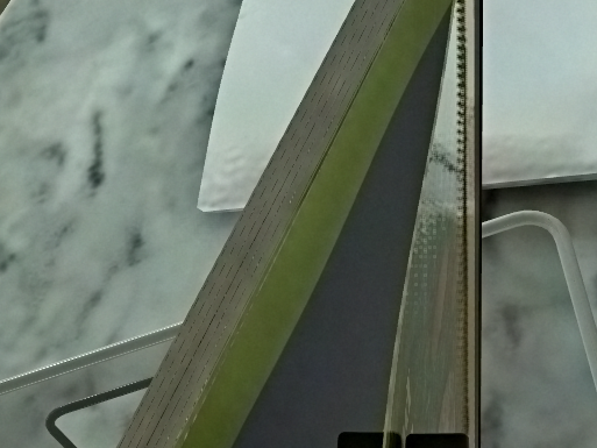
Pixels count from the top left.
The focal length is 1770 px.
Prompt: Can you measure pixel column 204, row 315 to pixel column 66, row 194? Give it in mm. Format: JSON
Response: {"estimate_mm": 371}

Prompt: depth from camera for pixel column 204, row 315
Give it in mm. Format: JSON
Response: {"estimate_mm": 189}

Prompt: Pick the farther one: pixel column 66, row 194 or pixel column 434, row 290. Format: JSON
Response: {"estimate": "pixel column 66, row 194"}

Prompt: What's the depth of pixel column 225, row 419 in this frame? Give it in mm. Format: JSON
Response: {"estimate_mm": 191}

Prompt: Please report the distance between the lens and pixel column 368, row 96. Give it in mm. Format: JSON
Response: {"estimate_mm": 209}

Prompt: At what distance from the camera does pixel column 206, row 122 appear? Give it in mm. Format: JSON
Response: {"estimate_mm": 552}

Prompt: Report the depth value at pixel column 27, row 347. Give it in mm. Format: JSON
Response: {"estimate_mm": 525}

